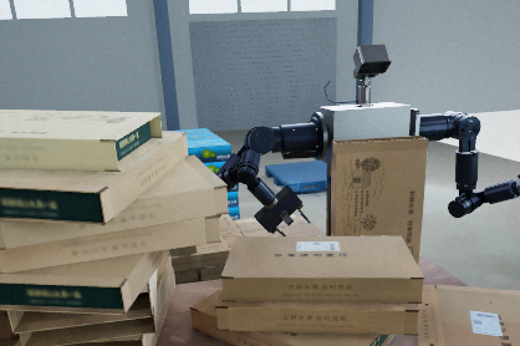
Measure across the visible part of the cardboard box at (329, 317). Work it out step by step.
True size ~ 52.7 cm
Edges: (216, 310), (416, 323)
Apparent size = sqrt((416 - 216)**2 + (323 - 310)**2) = 200 px
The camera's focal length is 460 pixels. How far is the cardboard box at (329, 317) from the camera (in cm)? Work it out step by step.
Distance from the camera = focal length * true size / apparent size = 460 * 52.7 / 200 = 121.2 cm
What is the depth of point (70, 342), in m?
1.121
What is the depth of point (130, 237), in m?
1.079
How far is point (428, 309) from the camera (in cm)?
145.2
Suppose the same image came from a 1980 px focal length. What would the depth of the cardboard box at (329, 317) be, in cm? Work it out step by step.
Distance from the camera = focal length * true size / apparent size = 1980 * 52.7 / 200 = 521.7 cm
